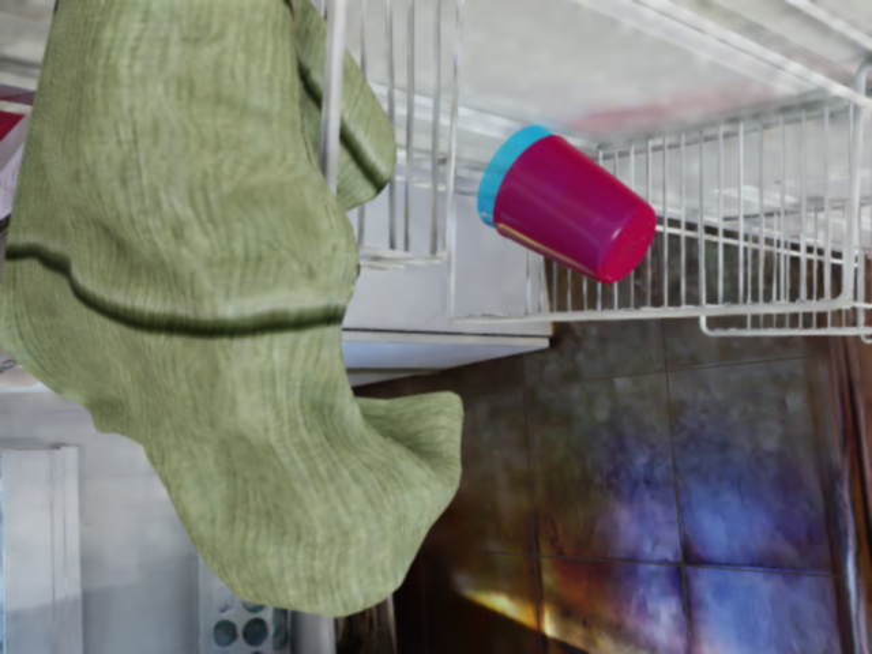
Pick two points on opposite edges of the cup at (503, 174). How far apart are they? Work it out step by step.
Real span: about 7.0 cm
Opposite edges: (479, 215), (535, 125)
Apparent span = sqrt((535 - 479)^2 + (215 - 125)^2) = 106 px
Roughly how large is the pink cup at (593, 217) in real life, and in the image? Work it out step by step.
Real span: about 10.3 cm
Opposite edges: (505, 173), (649, 245)
Apparent span = sqrt((649 - 505)^2 + (245 - 173)^2) = 161 px
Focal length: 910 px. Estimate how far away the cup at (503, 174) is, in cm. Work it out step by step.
Depth = focal length * real span / apparent span = 910 * 7.0 / 106 = 60.1 cm
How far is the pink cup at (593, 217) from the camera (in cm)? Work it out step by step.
Depth = focal length * real span / apparent span = 910 * 10.3 / 161 = 58.2 cm
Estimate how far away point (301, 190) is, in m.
0.211
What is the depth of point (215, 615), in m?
1.664
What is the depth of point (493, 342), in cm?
154.7
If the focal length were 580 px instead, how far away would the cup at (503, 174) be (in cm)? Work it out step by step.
Depth = focal length * real span / apparent span = 580 * 7.0 / 106 = 38.3 cm
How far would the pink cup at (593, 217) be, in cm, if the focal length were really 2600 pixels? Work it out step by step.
Depth = focal length * real span / apparent span = 2600 * 10.3 / 161 = 166.3 cm
